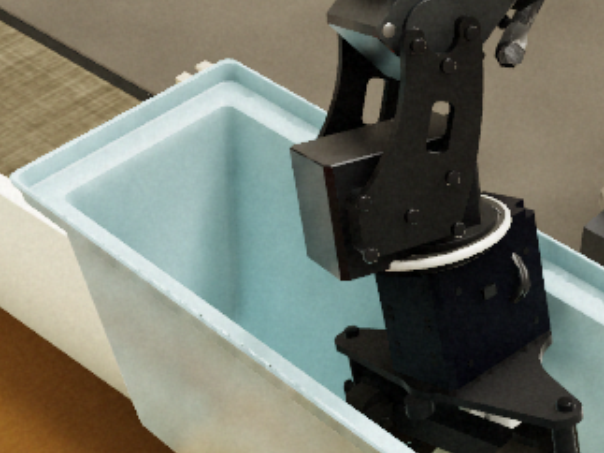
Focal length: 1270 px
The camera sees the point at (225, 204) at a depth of 52.1 cm.
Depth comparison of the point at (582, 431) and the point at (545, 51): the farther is the point at (545, 51).
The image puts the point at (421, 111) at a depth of 33.8 cm.
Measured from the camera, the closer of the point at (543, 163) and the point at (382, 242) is the point at (382, 242).
